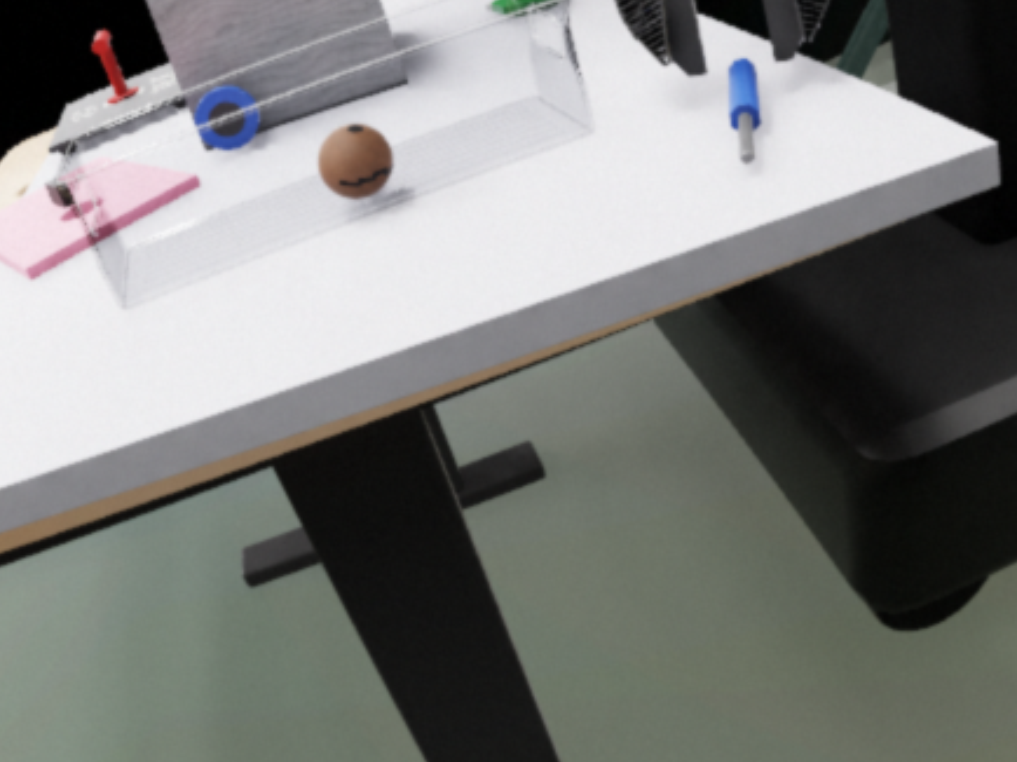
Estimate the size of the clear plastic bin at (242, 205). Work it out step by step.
True size ≈ 24.3 cm
Edges: (83, 227), (573, 42)
Size in pixels = √((573 - 83)² + (227 - 42)²) = 524 px
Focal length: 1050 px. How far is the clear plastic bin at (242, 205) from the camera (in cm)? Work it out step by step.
Depth = focal length × true size / size in pixels = 1050 × 24.3 / 524 = 48.7 cm
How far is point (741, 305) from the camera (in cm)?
91.2
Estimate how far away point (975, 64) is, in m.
0.767
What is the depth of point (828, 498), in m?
0.764
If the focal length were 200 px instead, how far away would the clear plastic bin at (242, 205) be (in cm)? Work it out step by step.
Depth = focal length × true size / size in pixels = 200 × 24.3 / 524 = 9.3 cm
